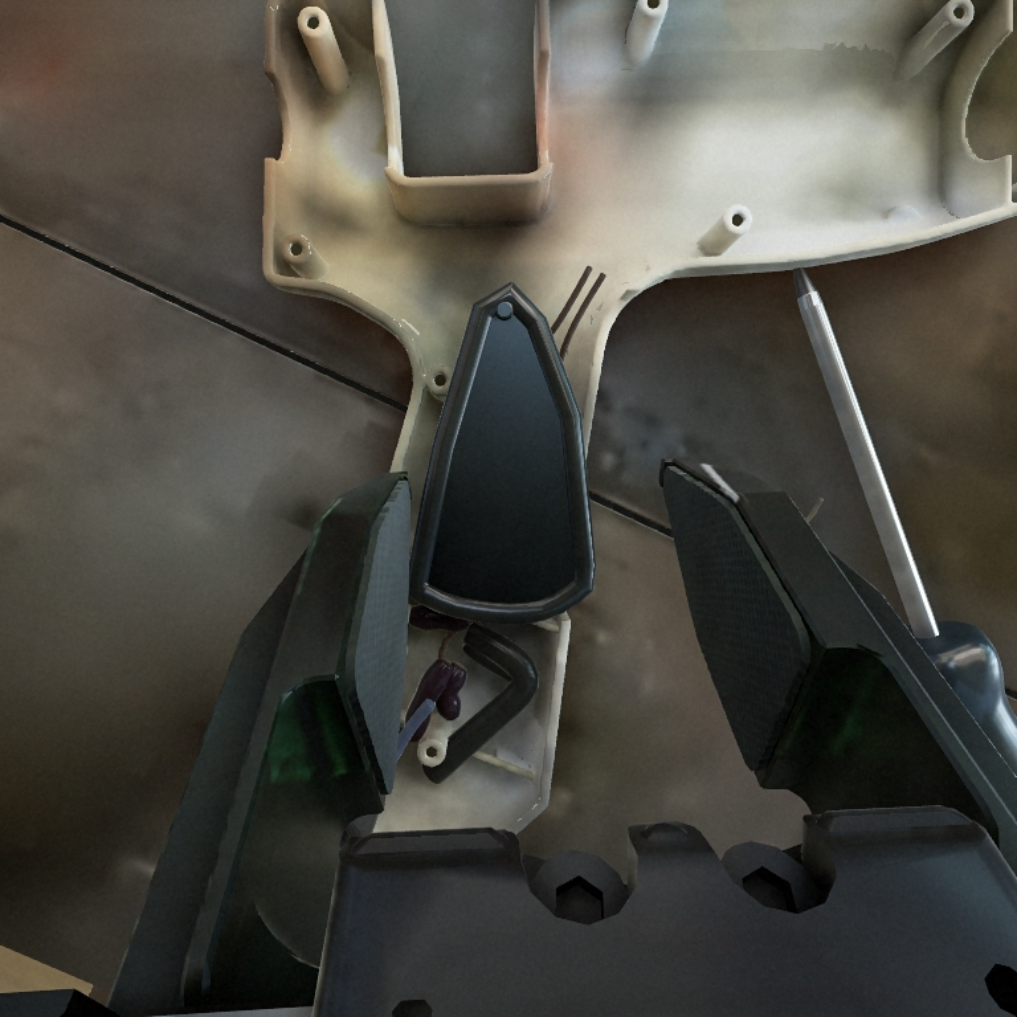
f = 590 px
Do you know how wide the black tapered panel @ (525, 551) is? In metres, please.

0.028 m or so.

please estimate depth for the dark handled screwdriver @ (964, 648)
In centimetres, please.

That's 11.3 cm.

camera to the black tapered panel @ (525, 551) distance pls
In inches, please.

The depth is 4.3 in.

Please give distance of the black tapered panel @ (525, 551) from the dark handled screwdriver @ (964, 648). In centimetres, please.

I'd say 8.6 cm.

